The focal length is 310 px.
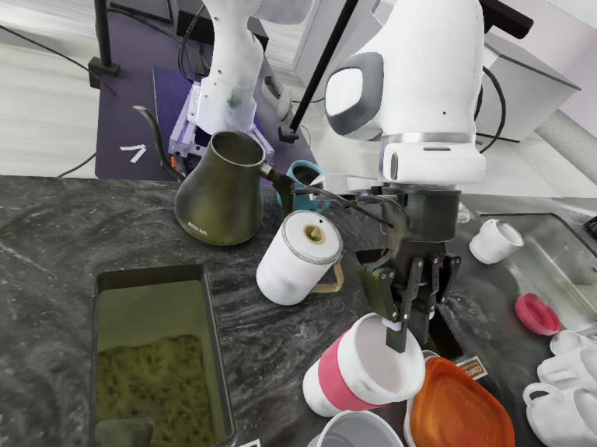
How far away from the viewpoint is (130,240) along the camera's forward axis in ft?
1.53

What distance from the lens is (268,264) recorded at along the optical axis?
45.6cm

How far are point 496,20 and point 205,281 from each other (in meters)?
0.88

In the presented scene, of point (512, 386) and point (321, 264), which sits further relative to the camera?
point (512, 386)

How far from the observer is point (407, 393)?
0.992 ft

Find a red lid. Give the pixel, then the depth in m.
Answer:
(531, 306), 0.733 m

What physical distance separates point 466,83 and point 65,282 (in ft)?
1.64

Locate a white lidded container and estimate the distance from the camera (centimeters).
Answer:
(288,281), 44.0 centimeters

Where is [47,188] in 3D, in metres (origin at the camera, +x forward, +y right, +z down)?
(0.468, -0.379, -0.053)

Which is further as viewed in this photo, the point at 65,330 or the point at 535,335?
the point at 535,335

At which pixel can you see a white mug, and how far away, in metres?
(494, 233), 0.734 metres

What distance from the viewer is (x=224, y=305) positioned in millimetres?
456

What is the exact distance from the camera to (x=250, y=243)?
546 mm

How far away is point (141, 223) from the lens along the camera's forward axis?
490 mm

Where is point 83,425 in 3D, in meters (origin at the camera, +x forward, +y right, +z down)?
(0.319, -0.222, 0.209)

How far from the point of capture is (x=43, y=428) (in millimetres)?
307

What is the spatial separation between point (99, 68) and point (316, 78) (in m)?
0.61

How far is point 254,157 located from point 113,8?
1032 millimetres

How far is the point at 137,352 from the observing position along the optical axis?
3.085ft

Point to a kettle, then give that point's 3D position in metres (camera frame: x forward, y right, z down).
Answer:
[232,182], at (0.443, -0.094, -0.058)

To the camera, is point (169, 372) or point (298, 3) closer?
point (298, 3)
